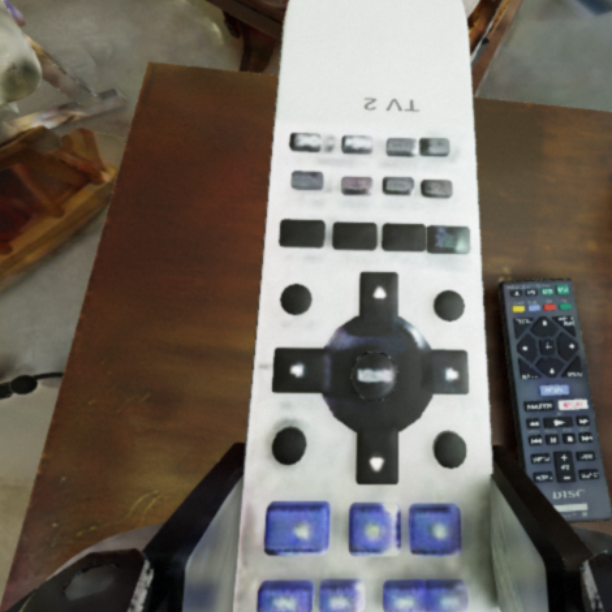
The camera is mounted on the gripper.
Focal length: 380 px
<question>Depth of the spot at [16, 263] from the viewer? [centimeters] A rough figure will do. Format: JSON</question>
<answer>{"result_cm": 86}</answer>
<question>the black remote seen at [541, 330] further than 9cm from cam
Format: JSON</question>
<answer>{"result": true}</answer>
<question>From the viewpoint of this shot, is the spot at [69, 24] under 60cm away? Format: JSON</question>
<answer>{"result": false}</answer>
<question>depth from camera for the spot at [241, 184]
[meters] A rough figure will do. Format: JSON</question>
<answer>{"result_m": 0.26}</answer>
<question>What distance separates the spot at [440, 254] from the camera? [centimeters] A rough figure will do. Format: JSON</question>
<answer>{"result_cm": 7}</answer>
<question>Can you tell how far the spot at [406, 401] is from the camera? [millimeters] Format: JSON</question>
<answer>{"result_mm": 74}</answer>
